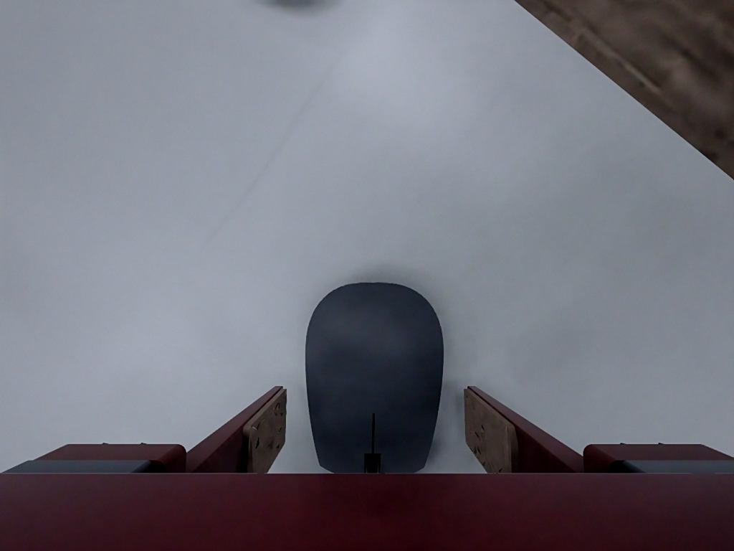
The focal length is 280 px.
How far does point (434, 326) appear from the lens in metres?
0.126

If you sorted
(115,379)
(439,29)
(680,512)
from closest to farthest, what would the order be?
(680,512) < (439,29) < (115,379)

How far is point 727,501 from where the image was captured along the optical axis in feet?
0.122

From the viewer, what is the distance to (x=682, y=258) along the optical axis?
12.7 centimetres

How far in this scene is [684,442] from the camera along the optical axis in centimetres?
13.5

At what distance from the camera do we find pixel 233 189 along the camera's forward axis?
0.500ft

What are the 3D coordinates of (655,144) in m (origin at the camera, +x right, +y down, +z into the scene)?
(0.126, -0.057, 0.123)

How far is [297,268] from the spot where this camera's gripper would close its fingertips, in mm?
82

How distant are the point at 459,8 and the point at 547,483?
17.5cm

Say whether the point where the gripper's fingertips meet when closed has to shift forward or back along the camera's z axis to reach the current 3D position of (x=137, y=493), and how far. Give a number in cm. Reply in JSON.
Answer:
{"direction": "back", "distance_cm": 8.2}

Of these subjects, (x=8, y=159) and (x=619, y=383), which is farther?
(x=8, y=159)

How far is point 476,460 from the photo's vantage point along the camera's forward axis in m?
0.151

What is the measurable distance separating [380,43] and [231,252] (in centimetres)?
12.9

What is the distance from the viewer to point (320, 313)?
0.419ft

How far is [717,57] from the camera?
2.401ft

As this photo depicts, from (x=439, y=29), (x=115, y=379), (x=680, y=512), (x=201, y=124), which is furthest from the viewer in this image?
(x=115, y=379)

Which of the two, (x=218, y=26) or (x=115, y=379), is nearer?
(x=218, y=26)

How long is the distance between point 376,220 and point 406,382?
0.078 m

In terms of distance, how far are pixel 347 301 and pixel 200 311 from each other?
0.312ft

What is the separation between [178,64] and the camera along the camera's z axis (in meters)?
0.149

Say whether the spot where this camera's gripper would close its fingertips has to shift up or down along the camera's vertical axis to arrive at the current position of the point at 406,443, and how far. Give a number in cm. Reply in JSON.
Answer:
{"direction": "down", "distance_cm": 1.8}

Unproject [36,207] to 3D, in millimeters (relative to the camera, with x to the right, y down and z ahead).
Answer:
(-200, -41, 171)

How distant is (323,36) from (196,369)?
0.192m

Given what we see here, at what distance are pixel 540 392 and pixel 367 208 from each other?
0.127 m

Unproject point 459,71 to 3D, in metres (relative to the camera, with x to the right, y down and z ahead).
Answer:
(0.043, -0.094, 0.131)

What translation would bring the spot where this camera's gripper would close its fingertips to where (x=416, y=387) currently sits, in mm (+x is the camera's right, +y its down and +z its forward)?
(18, -11, 2)

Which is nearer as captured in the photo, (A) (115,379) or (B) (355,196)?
(B) (355,196)
